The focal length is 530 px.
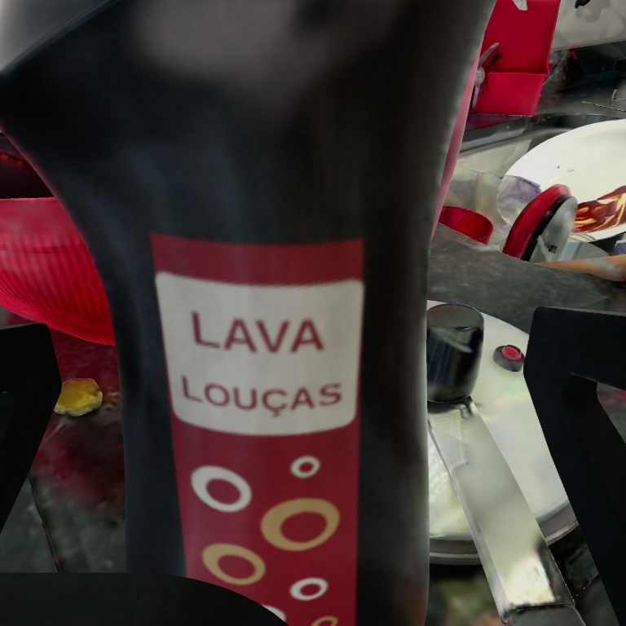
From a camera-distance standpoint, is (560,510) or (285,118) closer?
(285,118)

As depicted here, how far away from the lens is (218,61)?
2.42 inches

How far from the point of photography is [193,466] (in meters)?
0.105

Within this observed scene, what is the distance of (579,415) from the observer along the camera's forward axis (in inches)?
3.27

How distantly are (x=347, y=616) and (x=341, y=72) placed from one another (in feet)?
0.412

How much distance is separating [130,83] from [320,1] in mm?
25

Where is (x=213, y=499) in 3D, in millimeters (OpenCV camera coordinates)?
(-20, 38, 108)

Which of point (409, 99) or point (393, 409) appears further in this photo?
point (393, 409)

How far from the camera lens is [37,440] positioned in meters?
0.092

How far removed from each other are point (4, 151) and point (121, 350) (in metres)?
0.206

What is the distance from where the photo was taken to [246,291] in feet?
0.273

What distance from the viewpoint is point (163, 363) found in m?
0.096

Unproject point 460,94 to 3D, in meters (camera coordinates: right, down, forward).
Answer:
(0.022, -0.033, 0.079)

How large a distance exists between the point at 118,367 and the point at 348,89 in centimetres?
7.5

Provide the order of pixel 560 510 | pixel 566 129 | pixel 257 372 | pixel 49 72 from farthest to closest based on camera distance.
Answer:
pixel 566 129 → pixel 560 510 → pixel 257 372 → pixel 49 72

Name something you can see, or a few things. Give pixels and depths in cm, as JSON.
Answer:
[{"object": "yellow food scrap", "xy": [87, 394], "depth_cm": 26.5}]

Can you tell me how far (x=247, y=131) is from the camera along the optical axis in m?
0.068

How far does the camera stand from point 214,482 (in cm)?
10.5
